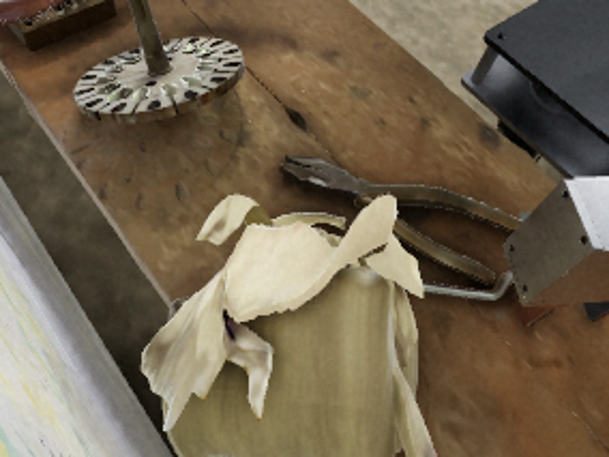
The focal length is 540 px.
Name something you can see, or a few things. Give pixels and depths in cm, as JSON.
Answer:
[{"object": "olive brown handled pliers", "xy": [348, 187], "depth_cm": 44.7}, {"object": "large slotted grey disc", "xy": [146, 84], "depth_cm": 43.2}]

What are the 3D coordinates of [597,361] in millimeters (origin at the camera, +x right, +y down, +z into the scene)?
(224, 97, 419)

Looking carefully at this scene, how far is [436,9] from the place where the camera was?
1281mm

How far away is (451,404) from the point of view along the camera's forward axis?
1.290ft

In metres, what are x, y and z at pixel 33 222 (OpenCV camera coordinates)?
(-0.441, -0.019, 0.922)

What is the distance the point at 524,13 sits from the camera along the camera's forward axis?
0.735 meters

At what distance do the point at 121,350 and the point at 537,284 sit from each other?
2.226 feet

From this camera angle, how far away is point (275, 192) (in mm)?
453

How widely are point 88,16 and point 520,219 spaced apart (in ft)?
1.410

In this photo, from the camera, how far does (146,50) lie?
1.401 feet

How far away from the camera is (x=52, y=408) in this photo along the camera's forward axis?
28.8 cm

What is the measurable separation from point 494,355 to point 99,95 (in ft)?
1.186

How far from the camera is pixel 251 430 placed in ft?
1.035

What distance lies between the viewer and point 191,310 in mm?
320

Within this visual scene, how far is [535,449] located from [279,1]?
1.533 feet
